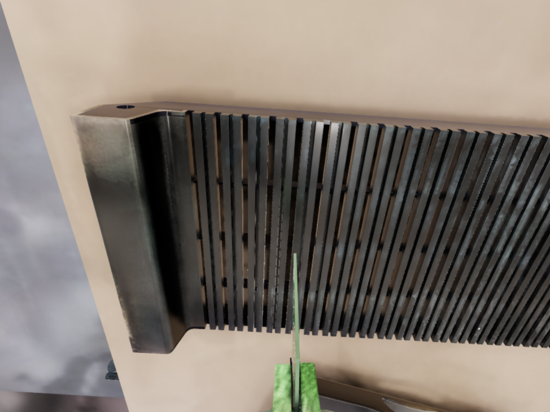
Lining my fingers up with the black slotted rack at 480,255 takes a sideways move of 132 mm right.
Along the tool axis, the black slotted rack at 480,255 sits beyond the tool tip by 74 mm.
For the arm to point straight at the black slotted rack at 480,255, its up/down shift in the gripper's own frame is 43 mm up.
